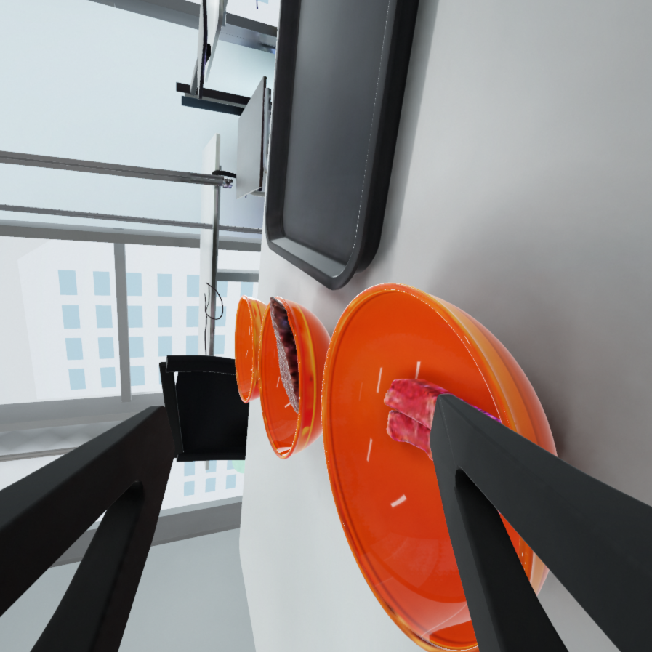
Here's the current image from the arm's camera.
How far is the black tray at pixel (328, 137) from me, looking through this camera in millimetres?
364 mm
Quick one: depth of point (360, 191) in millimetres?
303 mm
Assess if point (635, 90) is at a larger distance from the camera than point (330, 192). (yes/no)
No
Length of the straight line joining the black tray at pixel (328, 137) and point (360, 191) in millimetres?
104 mm
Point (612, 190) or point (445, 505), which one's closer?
Point (445, 505)
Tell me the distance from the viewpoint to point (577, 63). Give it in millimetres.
144 mm
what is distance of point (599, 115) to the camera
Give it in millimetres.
137 mm
